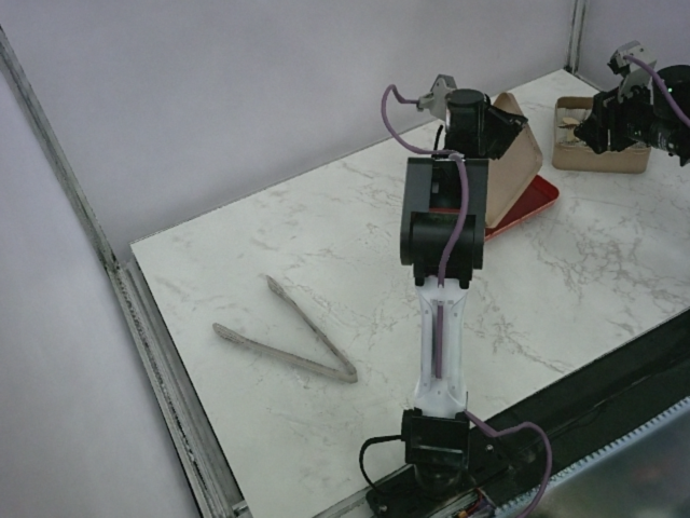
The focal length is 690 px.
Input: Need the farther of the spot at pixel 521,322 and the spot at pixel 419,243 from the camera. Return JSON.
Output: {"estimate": "spot at pixel 521,322"}
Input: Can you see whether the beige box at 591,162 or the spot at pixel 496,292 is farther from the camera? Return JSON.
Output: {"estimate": "beige box at 591,162"}
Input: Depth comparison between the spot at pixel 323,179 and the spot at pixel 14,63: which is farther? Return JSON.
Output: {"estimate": "spot at pixel 323,179"}
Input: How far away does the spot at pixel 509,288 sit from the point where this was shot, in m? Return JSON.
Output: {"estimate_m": 1.22}
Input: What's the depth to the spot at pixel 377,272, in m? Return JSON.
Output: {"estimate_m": 1.28}
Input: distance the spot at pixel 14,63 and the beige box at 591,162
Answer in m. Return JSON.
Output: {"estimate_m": 1.07}
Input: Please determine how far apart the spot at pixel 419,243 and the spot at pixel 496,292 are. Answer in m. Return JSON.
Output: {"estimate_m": 0.50}
